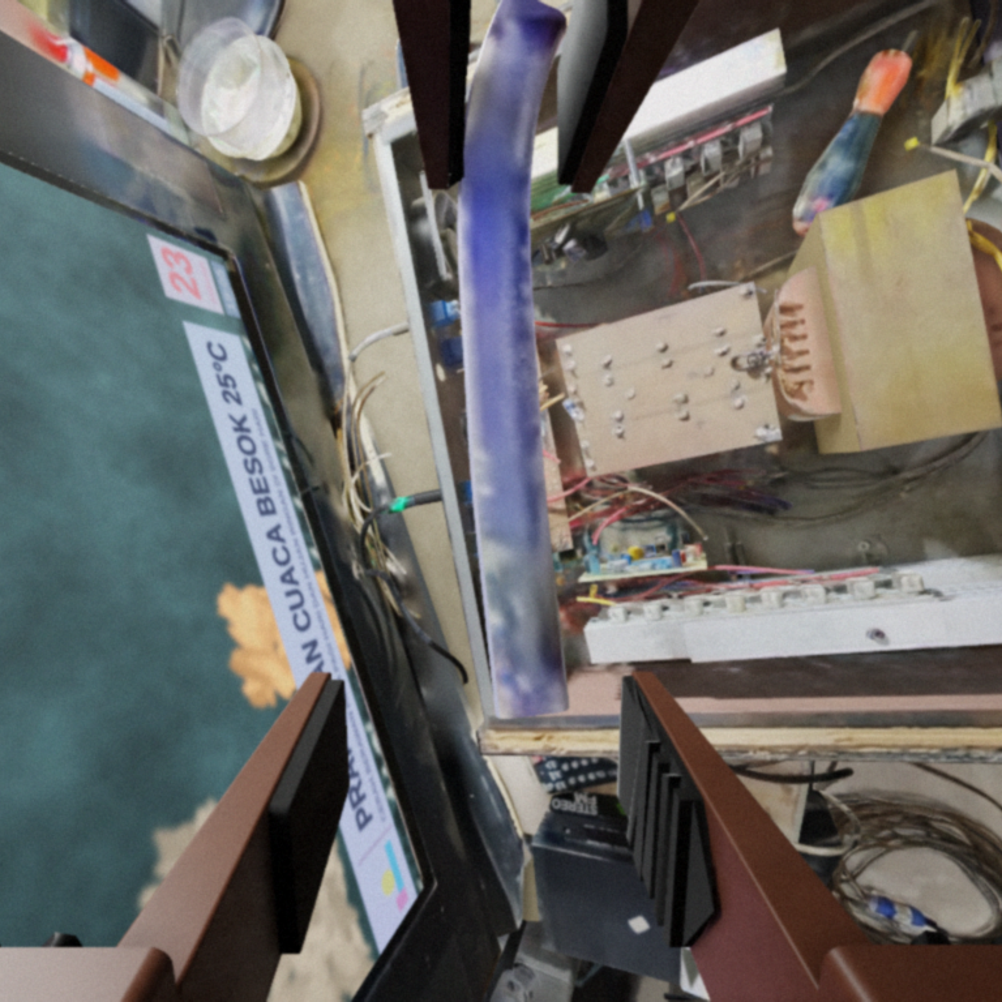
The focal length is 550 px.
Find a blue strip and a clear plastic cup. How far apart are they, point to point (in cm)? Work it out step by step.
Blue strip: at (489, 304), depth ≈ 10.9 cm
Clear plastic cup: at (225, 42), depth ≈ 52.7 cm
Gap across the image ≈ 46.7 cm
Depth gap = 52.7 − 10.9 = 41.8 cm
Distance = √(gap across the image² + depth gap²) = √(46.7² + 41.8²) = 62.7 cm
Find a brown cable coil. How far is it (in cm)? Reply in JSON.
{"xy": [880, 806], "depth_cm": 95.3}
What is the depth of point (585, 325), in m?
0.424
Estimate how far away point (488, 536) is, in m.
0.108
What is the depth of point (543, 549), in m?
0.108
